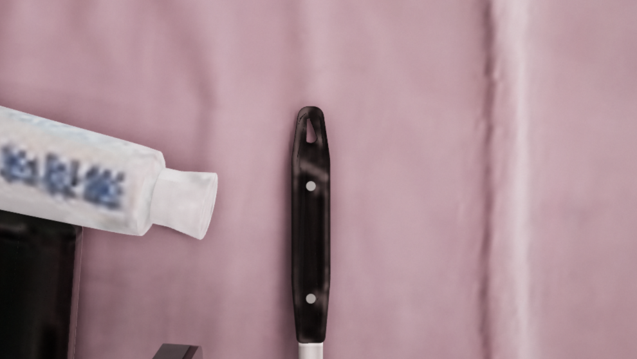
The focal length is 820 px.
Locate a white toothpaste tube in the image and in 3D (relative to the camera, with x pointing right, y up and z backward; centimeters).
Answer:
(82, 178), at (-9.1, 0.0, -31.8)

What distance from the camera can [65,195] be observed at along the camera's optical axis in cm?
32.0

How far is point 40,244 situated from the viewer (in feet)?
1.108

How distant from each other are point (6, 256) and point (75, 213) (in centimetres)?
4.1

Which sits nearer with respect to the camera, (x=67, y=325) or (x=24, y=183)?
(x=24, y=183)

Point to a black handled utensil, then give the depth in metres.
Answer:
(318,172), 0.333 metres

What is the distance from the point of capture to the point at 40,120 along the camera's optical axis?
0.330m

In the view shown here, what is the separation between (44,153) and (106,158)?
0.97 inches

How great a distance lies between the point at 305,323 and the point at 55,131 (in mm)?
124

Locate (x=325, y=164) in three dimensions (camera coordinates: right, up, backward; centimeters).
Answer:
(0.3, 0.6, -33.3)

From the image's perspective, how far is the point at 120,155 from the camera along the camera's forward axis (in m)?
0.320

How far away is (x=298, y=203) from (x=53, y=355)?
0.121 meters

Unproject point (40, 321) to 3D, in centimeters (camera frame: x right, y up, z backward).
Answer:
(-11.5, -5.9, -34.2)

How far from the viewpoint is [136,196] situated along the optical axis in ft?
1.033

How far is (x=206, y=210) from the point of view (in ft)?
1.073

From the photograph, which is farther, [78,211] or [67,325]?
[67,325]

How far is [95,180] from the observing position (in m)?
0.317

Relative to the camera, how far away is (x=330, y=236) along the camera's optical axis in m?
0.333
